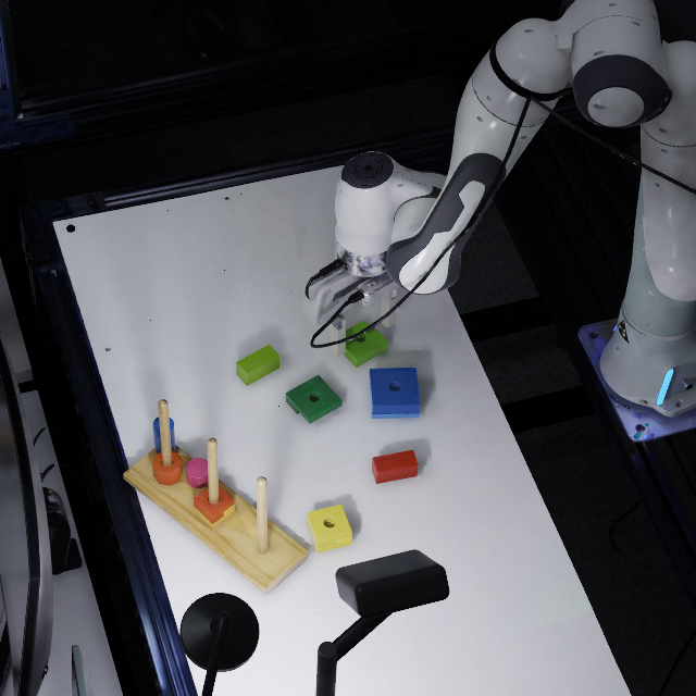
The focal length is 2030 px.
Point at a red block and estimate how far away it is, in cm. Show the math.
Pixel: (397, 460)
Endpoints: (372, 471), (417, 462)
Size in the image = sqrt((417 - 372)^2 + (471 - 462)^2) = 46 px
Real size ≈ 6.5 cm
Distance = focal length * real size / size in the image = 2030 * 6.5 / 46 = 286.8 cm
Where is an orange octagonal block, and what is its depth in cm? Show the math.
Pixel: (163, 473)
Endpoints: (152, 468), (182, 468)
Size in the image = 182 - 152 = 30 px
Real size ≈ 4.2 cm
Distance = focal length * real size / size in the image = 2030 * 4.2 / 30 = 284.2 cm
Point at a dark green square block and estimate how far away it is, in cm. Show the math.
Pixel: (314, 410)
Endpoints: (293, 410), (331, 389)
Size in the image = sqrt((331 - 293)^2 + (410 - 389)^2) = 43 px
Real size ≈ 6.4 cm
Distance = focal length * real size / size in the image = 2030 * 6.4 / 43 = 302.1 cm
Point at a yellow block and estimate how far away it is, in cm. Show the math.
Pixel: (317, 517)
Endpoints: (311, 531), (347, 519)
Size in the image = sqrt((347 - 311)^2 + (531 - 519)^2) = 38 px
Real size ≈ 5.4 cm
Distance = focal length * real size / size in the image = 2030 * 5.4 / 38 = 288.5 cm
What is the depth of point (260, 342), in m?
3.030
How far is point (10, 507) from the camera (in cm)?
274.6
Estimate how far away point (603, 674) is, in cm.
269.7
